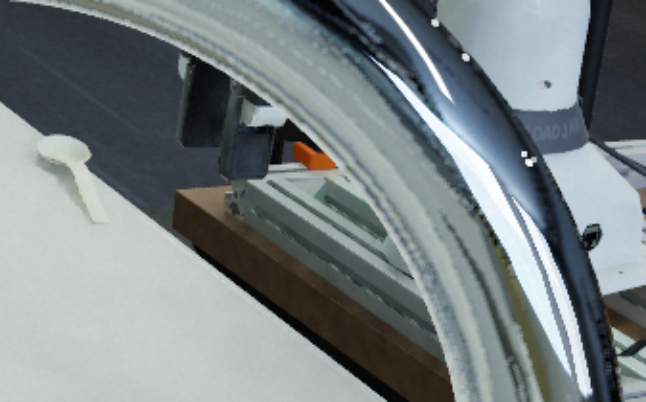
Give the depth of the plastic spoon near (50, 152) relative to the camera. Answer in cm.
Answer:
139.1 cm.
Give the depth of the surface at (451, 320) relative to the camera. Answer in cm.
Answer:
33.3 cm.
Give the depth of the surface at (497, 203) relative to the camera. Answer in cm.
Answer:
32.3 cm.
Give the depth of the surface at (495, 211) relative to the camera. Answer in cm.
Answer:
32.3 cm.
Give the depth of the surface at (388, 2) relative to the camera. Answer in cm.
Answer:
31.8 cm.
